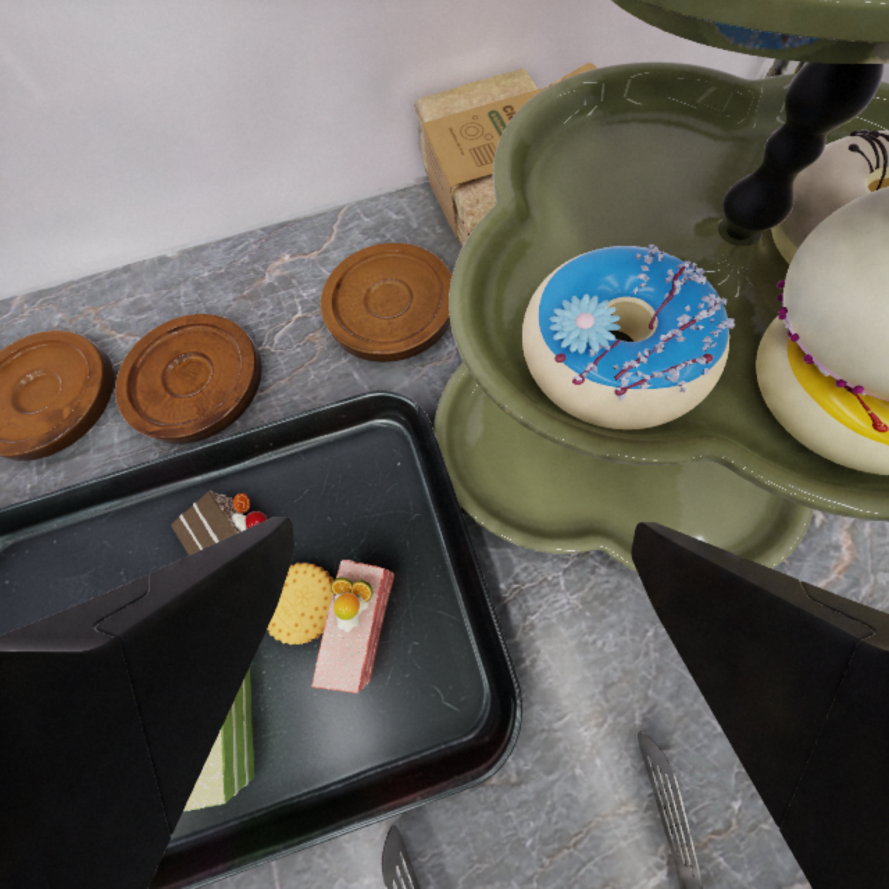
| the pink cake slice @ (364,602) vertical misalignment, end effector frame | 0.10 m down |
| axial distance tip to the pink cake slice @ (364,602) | 0.10 m |
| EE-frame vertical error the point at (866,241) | 0.07 m up |
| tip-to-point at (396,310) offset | 0.04 m left, 0.05 m up, 0.27 m forward |
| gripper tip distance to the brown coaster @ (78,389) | 0.38 m |
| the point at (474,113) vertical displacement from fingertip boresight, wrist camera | 0.20 m up |
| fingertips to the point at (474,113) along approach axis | 0.32 m |
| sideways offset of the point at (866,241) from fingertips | 0.11 m right |
